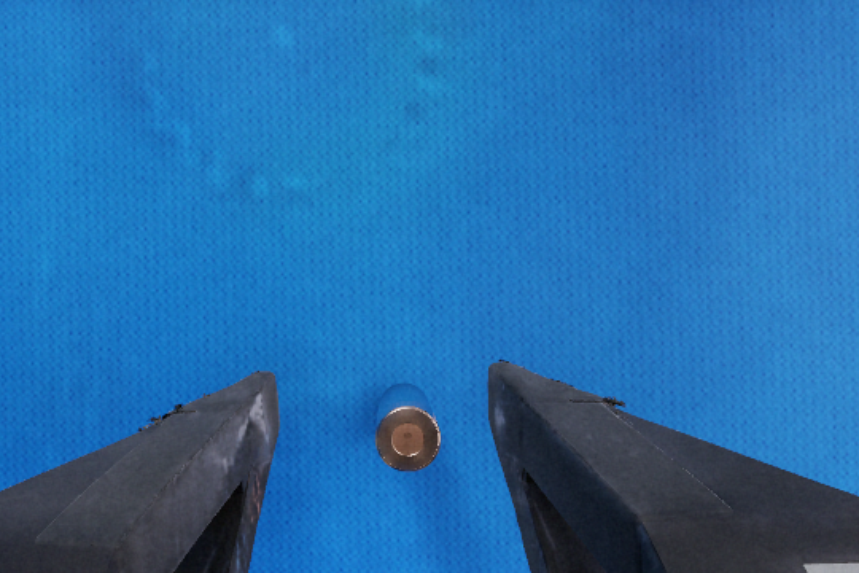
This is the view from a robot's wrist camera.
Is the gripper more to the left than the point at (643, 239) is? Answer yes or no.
yes
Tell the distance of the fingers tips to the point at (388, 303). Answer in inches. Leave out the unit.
2.1
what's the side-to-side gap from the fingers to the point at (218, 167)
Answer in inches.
left 1.5
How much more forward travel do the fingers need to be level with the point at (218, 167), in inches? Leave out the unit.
2.7
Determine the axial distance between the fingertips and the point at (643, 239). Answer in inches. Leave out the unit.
2.3
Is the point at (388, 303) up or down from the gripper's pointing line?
down
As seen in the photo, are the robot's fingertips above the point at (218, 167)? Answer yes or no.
no
